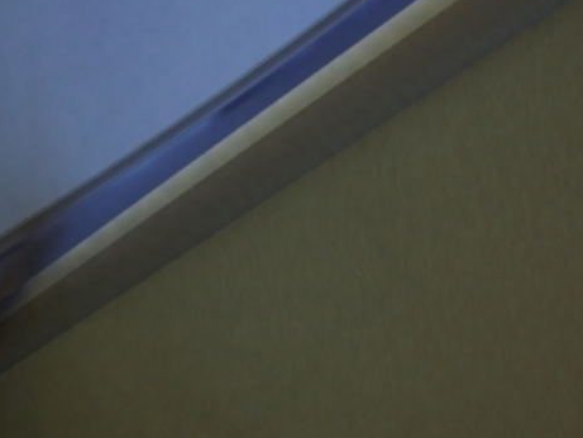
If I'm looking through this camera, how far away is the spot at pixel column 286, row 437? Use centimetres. around 48.1 centimeters
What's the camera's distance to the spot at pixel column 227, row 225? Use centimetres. around 48.2 centimeters
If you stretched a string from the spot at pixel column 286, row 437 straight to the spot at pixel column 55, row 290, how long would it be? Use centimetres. around 7.6 centimeters
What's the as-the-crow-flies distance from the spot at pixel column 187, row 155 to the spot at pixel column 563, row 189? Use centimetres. around 18.8 centimeters
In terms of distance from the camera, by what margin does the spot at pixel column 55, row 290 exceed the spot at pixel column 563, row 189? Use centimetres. around 15.1 centimeters
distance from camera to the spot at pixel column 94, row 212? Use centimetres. around 57.0 centimeters
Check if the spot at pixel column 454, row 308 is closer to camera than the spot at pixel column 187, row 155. yes
